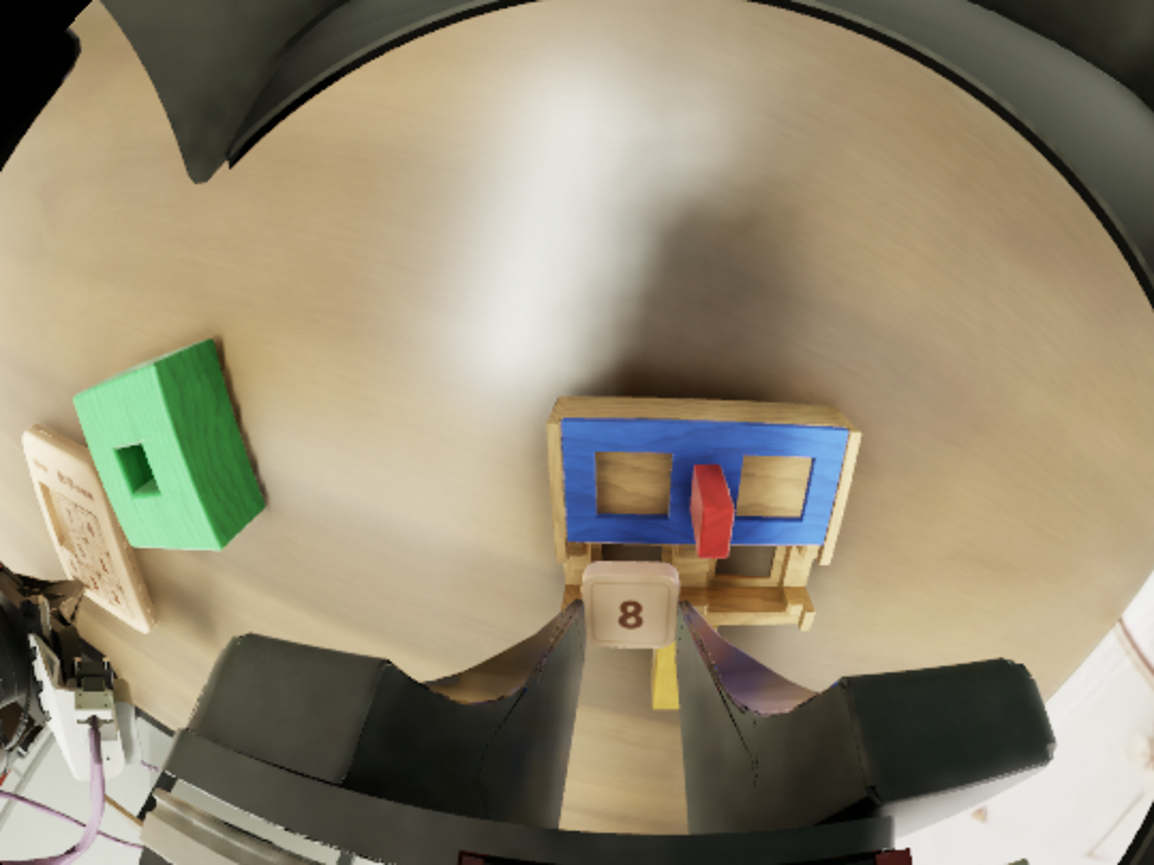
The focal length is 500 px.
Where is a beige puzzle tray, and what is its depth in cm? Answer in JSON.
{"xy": [69, 459], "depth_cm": 15.5}
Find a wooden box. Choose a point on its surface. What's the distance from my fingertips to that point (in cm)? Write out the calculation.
Where the fingertips would meet: at (629, 595), depth ≈ 14.2 cm
Wooden box: at (769, 463), depth ≈ 14.3 cm
Forward = object depth − fingertip depth = 14.3 − 14.2 = 0.1 cm
Right of the fingertips ≈ 4.1 cm
Down from the fingertips ≈ -3.8 cm
Straight-line distance = √(forward² + right² + down²) = √(0.1² + 4.1² + (-3.8)²) = 5.6 cm
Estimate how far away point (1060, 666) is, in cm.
22.6
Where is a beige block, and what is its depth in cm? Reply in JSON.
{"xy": [632, 596], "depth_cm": 14.0}
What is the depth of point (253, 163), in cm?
11.2
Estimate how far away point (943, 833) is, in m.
0.283
